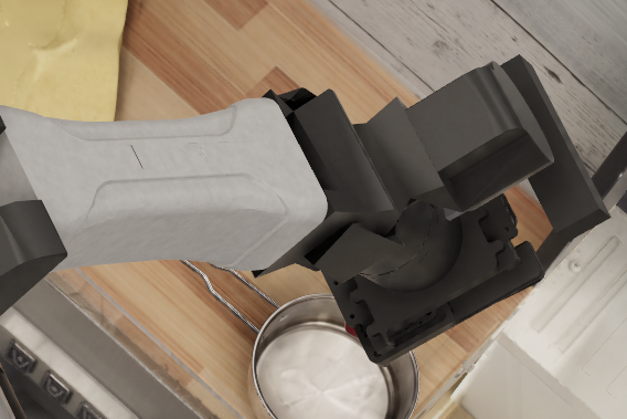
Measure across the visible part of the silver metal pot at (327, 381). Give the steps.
Real size ≈ 7.7 cm
Opposite edges: (250, 402), (327, 293)
Size in pixels = √((327 − 250)² + (402 − 293)²) = 133 px
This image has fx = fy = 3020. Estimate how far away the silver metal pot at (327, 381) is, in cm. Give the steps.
Depth = focal length × real size / size in pixels = 3020 × 7.7 / 133 = 174.8 cm
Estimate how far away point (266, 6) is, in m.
1.817
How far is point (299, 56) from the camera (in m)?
1.808
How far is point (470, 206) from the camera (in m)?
1.446
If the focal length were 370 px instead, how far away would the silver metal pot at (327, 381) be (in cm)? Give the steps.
Depth = focal length × real size / size in pixels = 370 × 7.7 / 133 = 21.4 cm
